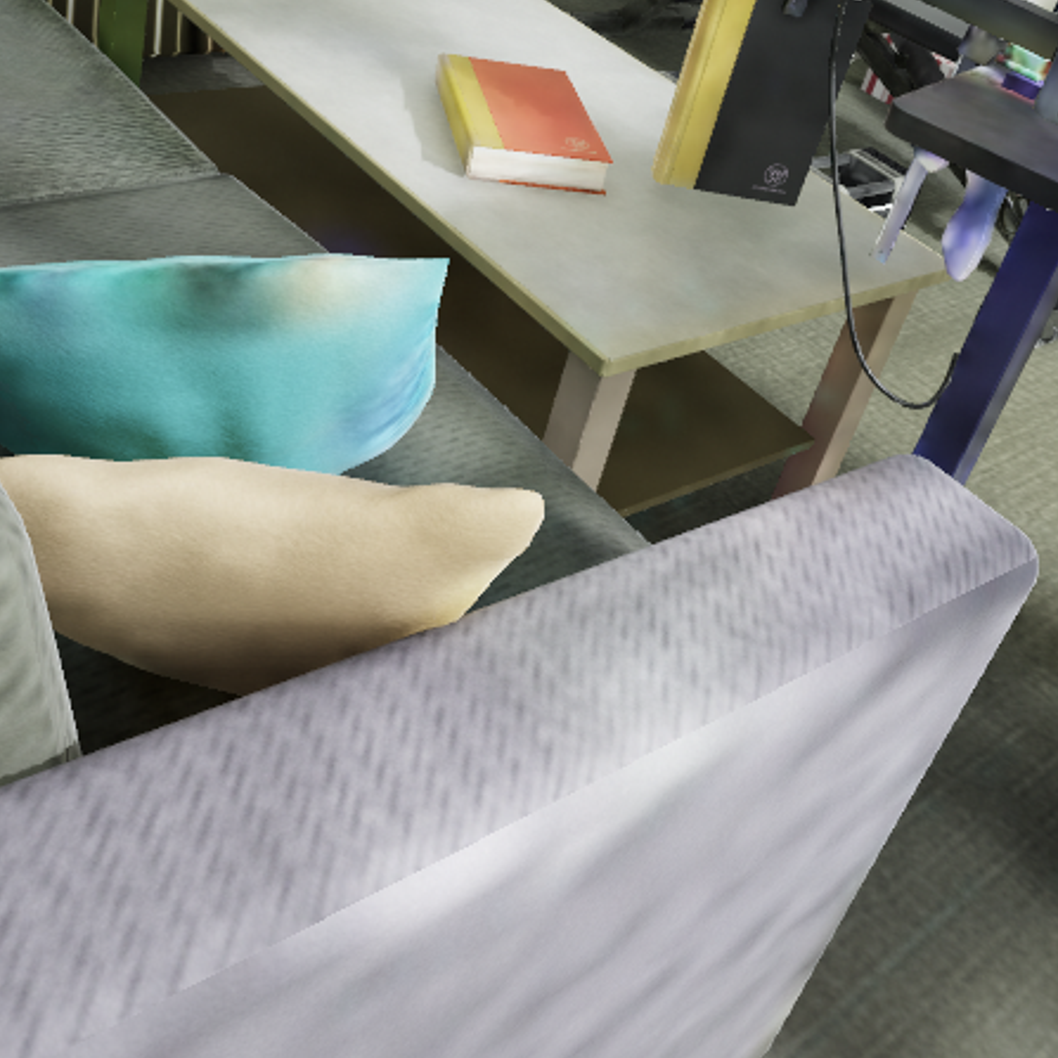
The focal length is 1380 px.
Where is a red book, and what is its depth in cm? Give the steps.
Position in the image: (495, 102)
Edges: (445, 114), (598, 136)
Apparent span = sqrt((598 - 445)^2 + (136 - 114)^2) = 155 px
True span: about 17.6 cm
Depth = focal length * true span / apparent span = 1380 * 17.6 / 155 = 156.7 cm
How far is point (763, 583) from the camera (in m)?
0.733
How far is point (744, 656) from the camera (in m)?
0.681
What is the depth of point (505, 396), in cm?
162.0
